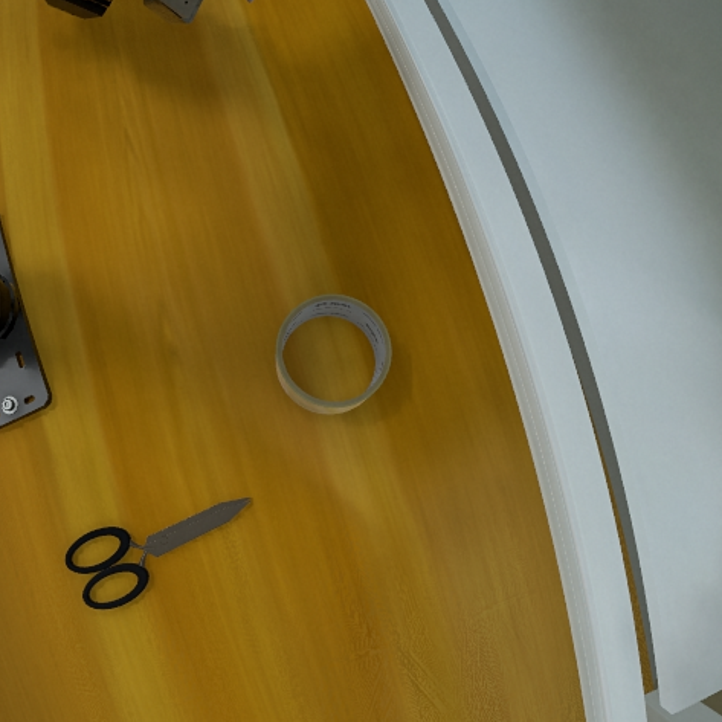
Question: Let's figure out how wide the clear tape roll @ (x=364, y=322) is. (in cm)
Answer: Close to 8.5 cm.

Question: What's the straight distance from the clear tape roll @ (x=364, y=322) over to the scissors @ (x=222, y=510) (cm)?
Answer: About 18.3 cm.

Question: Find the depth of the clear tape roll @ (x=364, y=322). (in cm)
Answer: 46.0 cm from the camera.

